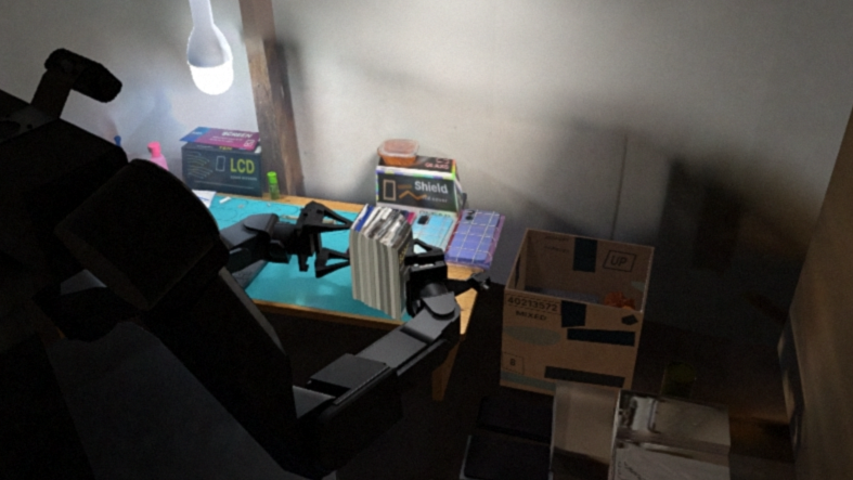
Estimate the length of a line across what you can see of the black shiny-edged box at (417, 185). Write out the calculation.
Physical size ≈ 18.0 cm
Edges: (376, 182), (461, 189)
Size in pixels = √((461 - 376)² + (189 - 182)²) = 85 px
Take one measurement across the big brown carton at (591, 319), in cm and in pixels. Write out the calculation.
Physical size ≈ 25.9 cm
Edges: (504, 305), (641, 328)
Size in pixels = √((641 - 504)² + (328 - 305)²) = 139 px
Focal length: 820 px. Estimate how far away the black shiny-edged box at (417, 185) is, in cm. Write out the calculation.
Distance from the camera = focal length × physical size / size in pixels = 820 × 18.0 / 85 = 173.6 cm
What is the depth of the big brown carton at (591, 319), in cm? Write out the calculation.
Distance from the camera = focal length × physical size / size in pixels = 820 × 25.9 / 139 = 152.8 cm
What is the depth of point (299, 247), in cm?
144.1
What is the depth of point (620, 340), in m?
1.528
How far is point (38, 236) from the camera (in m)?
0.819
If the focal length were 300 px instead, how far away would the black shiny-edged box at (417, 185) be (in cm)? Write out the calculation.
Distance from the camera = focal length × physical size / size in pixels = 300 × 18.0 / 85 = 63.5 cm
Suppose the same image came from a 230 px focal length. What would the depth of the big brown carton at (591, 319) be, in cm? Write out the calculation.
Distance from the camera = focal length × physical size / size in pixels = 230 × 25.9 / 139 = 42.9 cm
